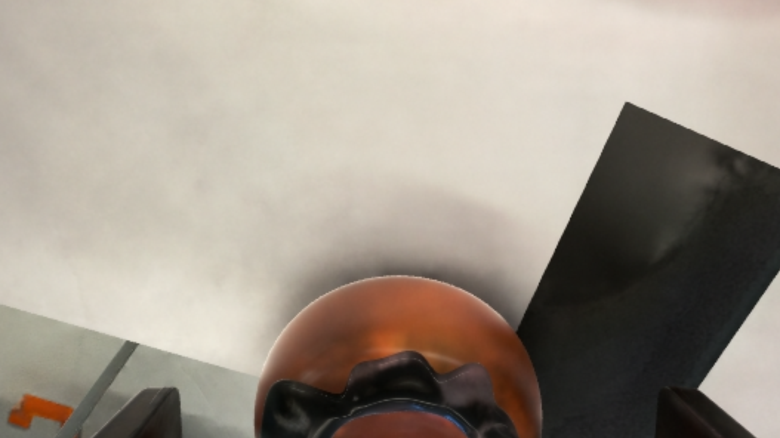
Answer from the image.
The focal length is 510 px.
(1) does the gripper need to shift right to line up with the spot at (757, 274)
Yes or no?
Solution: Yes
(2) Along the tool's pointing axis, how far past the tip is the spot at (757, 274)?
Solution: 0.4 in
